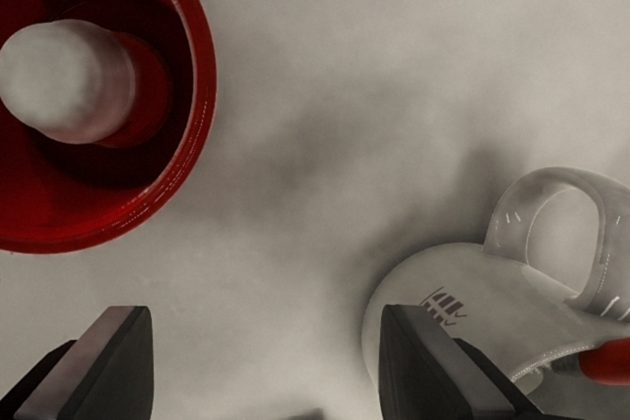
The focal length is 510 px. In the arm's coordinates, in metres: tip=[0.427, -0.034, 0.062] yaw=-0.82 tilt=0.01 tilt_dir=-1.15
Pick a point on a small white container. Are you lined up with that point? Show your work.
Small white container: at (124, 84)
Where the gripper would land: (263, 219)
Gap right in the picture ≈ -0.041 m
Gap up in the picture ≈ 0.052 m
Picture right, in the arm's axes = (cos(yaw), sin(yaw)) = (cos(-0.82), sin(-0.82)) = (0.682, -0.731)
Picture up, in the arm's axes = (-sin(yaw), cos(yaw)) = (0.731, 0.682)
Move = gap right * picture right + gap up * picture up = -0.041 * (0.682, -0.731) + 0.052 * (0.731, 0.682) = (0.010, 0.065) m
Goal = tip + move = (0.427, -0.034) + (0.010, 0.065) = (0.437, 0.031) m
Distance to move = sqrt(0.010^2 + 0.065^2) = 0.066 m
Lined up (within 0.02 m)? 0.066 >= 0.02, so no
